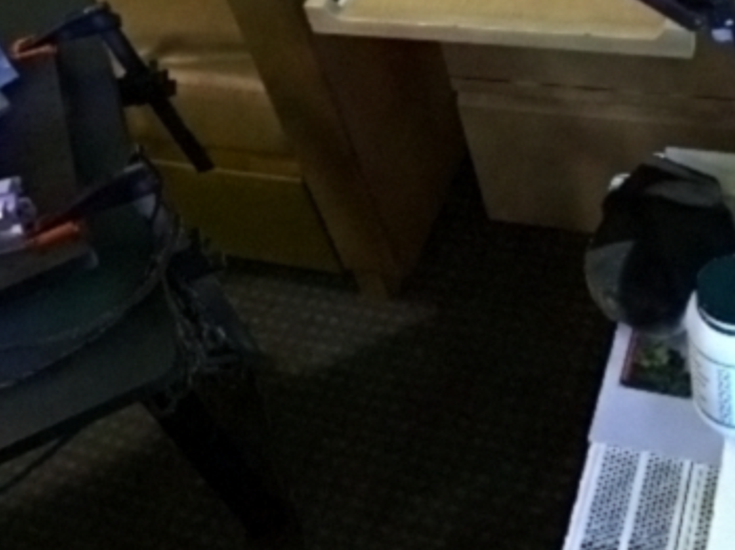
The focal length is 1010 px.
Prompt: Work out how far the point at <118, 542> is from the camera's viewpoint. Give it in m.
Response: 1.5 meters

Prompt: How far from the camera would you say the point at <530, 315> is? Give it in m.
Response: 1.6 meters

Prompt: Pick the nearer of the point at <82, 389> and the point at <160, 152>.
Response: The point at <82, 389>

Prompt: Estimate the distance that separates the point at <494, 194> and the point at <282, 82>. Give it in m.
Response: 0.4 meters

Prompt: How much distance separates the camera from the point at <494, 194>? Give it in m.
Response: 1.5 meters

